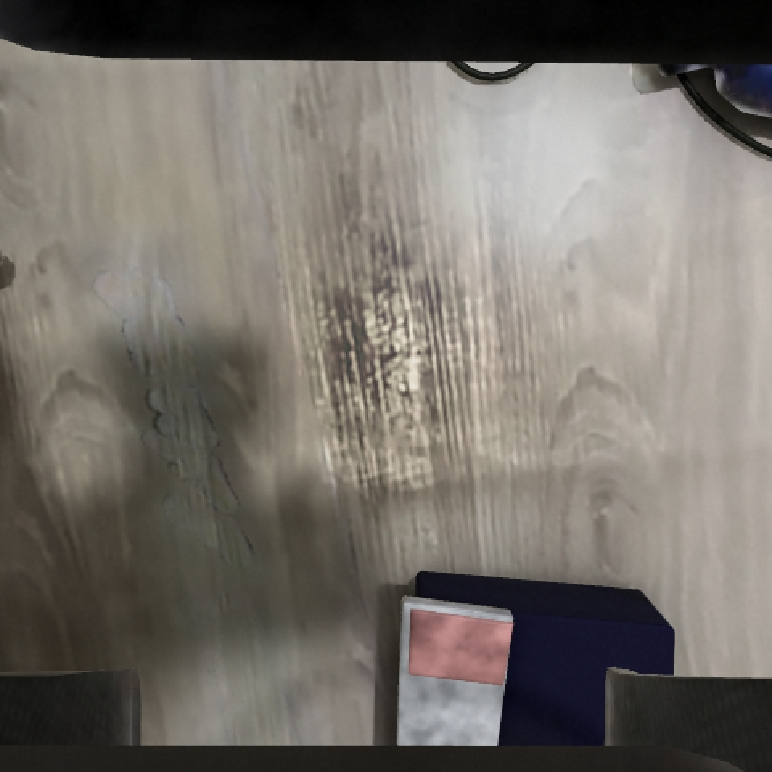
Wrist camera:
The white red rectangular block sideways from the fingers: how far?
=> Probably 3.6 centimetres to the right.
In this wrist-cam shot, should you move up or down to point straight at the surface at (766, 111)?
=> Up in the wrist-cam view.
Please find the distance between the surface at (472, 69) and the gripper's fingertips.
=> Looks like 32.2 centimetres.
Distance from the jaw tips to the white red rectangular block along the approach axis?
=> 23.7 centimetres more.
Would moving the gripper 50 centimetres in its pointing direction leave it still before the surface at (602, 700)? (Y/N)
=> N
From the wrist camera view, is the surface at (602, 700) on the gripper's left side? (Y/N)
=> N
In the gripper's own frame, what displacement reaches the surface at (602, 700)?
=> Move 10.2 centimetres to the right, 10.8 centimetres down and 25.1 centimetres forward.
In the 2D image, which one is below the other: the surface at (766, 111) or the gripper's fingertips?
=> In the 2D image, the gripper's fingertips are below the surface at (766, 111).
